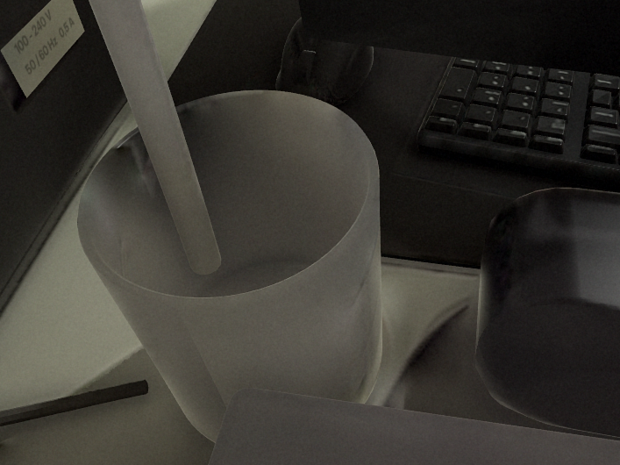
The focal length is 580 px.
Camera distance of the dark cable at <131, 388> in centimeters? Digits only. 23.4
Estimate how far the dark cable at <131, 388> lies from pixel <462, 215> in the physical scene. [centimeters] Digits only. 17.1
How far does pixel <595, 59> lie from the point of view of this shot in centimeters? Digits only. 15.0
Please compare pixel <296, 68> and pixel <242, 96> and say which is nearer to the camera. pixel <242, 96>
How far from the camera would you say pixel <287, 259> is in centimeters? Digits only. 26.4
